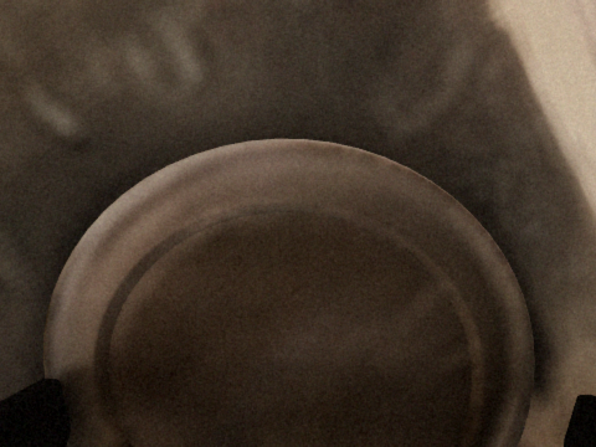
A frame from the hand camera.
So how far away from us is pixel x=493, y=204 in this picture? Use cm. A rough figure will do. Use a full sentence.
Pixel x=493, y=204 appears at a camera distance of 10 cm.

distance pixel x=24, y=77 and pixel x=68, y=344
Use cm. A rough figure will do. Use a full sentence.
From pixel x=24, y=77 to pixel x=68, y=344 it is 5 cm.

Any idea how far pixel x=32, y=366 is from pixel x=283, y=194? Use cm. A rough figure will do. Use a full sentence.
The estimated distance from pixel x=283, y=194 to pixel x=32, y=366 is 7 cm.

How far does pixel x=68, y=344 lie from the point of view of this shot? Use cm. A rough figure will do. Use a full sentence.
Looking through the camera, pixel x=68, y=344 is about 11 cm away.

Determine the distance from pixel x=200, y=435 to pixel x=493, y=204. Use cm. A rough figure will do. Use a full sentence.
Pixel x=493, y=204 lies at a distance from pixel x=200, y=435 of about 7 cm.

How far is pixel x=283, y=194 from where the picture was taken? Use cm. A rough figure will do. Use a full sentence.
The photo places pixel x=283, y=194 at a depth of 10 cm.

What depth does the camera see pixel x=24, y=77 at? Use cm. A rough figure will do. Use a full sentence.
Pixel x=24, y=77 lies at roughly 10 cm from the camera.

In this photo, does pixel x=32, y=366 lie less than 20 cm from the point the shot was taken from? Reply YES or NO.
YES

